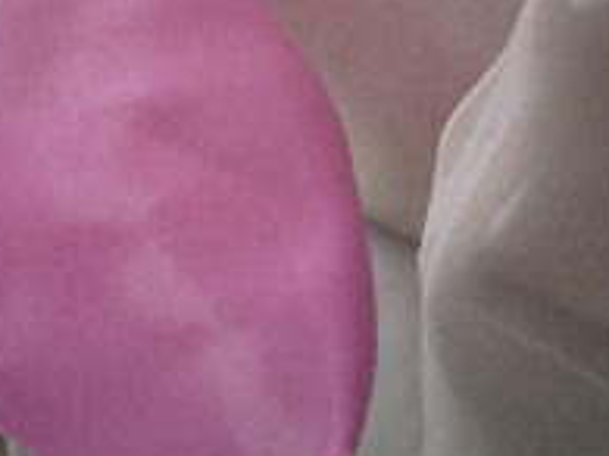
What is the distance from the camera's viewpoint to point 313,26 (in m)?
0.354

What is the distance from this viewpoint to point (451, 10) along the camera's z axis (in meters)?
0.320

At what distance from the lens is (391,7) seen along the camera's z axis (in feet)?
1.089

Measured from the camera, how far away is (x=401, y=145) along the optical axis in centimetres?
36.3

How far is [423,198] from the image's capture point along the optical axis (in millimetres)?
371

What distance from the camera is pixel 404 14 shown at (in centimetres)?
33.1

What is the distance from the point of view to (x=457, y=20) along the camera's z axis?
1.054ft

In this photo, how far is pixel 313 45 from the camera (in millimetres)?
359

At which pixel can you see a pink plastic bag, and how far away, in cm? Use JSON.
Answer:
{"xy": [126, 332], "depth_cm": 27.7}
